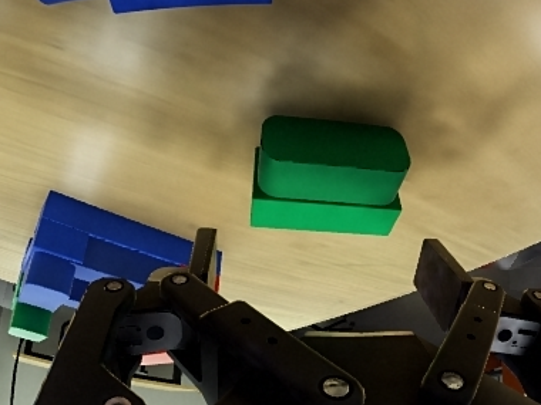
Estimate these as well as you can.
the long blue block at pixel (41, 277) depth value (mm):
194
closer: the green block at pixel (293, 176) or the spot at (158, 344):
spot at (158, 344)
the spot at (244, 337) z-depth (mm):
82
